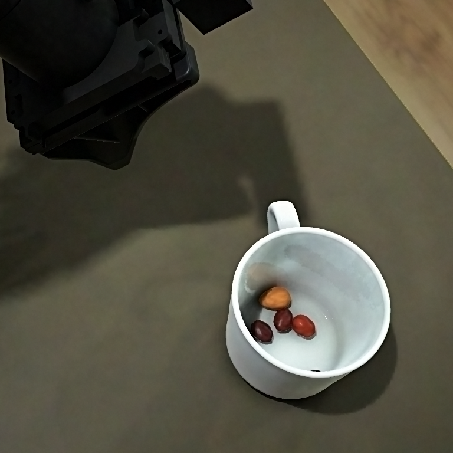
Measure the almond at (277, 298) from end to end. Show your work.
True size ≈ 2.0 cm
Opposite edges: (259, 298), (290, 298)
Apparent size = 290 − 259 = 31 px
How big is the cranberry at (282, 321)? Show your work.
True size ≈ 1.5 cm
Opposite edges: (282, 308), (282, 331)
Apparent size = 331 − 308 = 23 px
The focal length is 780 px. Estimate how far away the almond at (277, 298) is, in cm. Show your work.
Depth = focal length × true size ÷ apparent size = 780 × 2.0 ÷ 31 = 50.3 cm
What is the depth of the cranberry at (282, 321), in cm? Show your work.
Depth = focal length × true size ÷ apparent size = 780 × 1.5 ÷ 23 = 50.9 cm
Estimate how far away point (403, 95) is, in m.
1.801
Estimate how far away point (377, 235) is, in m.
0.548
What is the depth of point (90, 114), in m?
0.396
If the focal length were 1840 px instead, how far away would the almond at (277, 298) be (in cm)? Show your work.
Depth = focal length × true size ÷ apparent size = 1840 × 2.0 ÷ 31 = 118.7 cm
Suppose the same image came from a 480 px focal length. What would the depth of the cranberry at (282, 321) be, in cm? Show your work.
Depth = focal length × true size ÷ apparent size = 480 × 1.5 ÷ 23 = 31.3 cm
